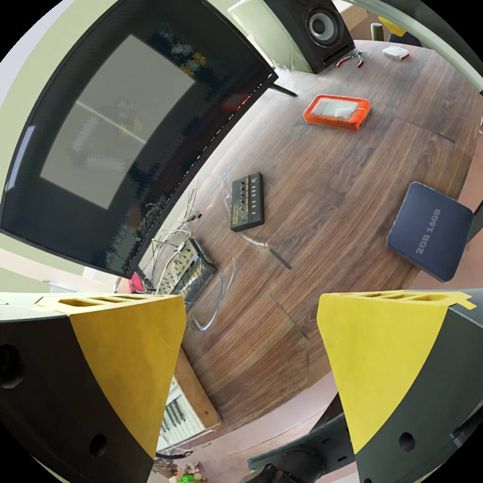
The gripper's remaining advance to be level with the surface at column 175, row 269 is 347 mm.
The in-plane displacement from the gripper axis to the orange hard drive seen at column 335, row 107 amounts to 182 mm to the right and 243 mm up.
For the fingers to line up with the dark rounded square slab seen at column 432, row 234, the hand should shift 227 mm to the right.
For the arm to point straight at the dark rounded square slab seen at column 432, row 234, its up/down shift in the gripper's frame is 19 mm up.
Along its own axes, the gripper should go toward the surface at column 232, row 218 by 22 mm to the left and 12 mm up.
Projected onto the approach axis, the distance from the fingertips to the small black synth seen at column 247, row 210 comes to 306 mm.
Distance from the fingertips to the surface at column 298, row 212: 275 mm.
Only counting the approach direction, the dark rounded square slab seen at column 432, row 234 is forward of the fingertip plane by 97 mm.
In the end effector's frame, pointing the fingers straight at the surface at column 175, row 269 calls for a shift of 152 mm to the left and 103 mm down.
